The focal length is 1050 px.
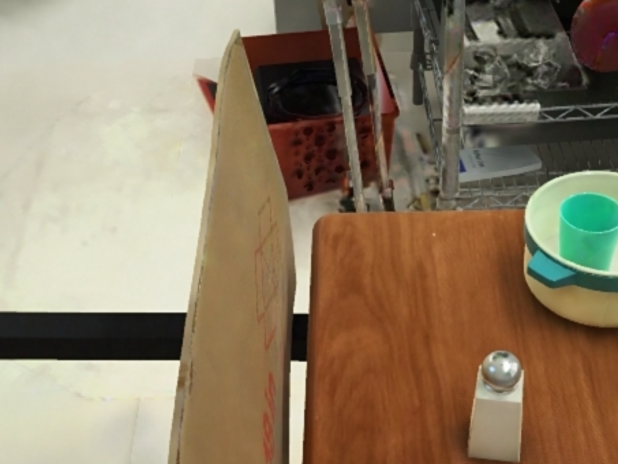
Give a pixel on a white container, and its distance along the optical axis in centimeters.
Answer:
(501, 389), 64.9 centimeters

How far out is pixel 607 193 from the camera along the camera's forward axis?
2.720 ft

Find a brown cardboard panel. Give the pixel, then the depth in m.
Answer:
(223,390), 0.606 m

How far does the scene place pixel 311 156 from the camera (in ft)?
6.819

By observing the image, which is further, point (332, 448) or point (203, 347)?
point (332, 448)

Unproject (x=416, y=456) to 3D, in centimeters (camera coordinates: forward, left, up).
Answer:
(69.0, -7.2, -14.9)

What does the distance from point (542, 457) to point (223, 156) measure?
0.963 feet

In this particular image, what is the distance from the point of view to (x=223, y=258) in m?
0.664

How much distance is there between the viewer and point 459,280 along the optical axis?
32.33 inches

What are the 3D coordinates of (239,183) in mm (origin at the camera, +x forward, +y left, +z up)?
(755, 49, 35)

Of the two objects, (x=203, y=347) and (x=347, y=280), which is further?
(x=347, y=280)

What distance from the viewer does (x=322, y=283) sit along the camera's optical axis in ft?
2.715

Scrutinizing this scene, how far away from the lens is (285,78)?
2175mm

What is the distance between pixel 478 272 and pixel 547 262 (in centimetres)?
8.9

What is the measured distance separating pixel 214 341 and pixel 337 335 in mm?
190

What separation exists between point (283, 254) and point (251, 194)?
0.347 ft

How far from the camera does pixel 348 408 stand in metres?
0.726

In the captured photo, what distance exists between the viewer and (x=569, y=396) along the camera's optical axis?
0.722 m
